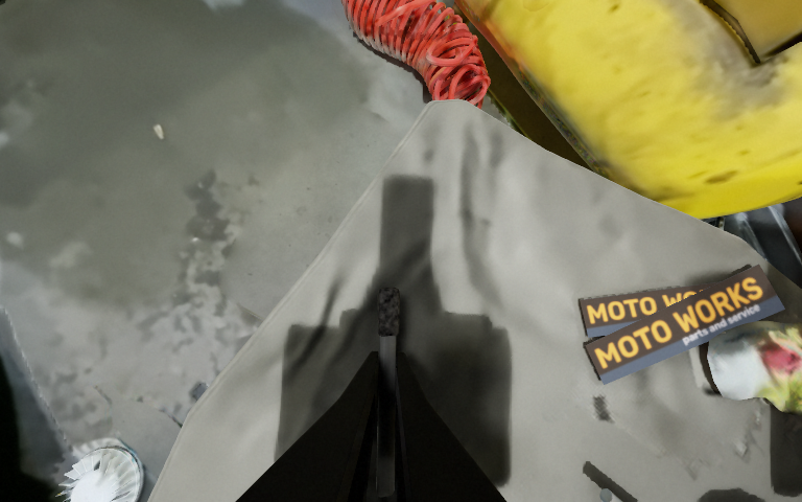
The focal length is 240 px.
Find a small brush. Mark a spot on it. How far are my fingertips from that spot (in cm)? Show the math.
Where the fingertips would meet: pixel (387, 363), depth ≈ 10.2 cm
Small brush: pixel (384, 471), depth ≈ 9.4 cm
Ahead = object depth − fingertip depth = 9.4 − 10.2 = -0.8 cm
Right of the fingertips ≈ -0.1 cm
Down from the fingertips ≈ 3.8 cm
Distance = √(ahead² + right² + down²) = √((-0.8)² + (-0.1)² + 3.8²) = 3.9 cm
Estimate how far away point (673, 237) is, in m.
0.129
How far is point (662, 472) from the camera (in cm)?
11.3
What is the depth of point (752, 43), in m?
0.211
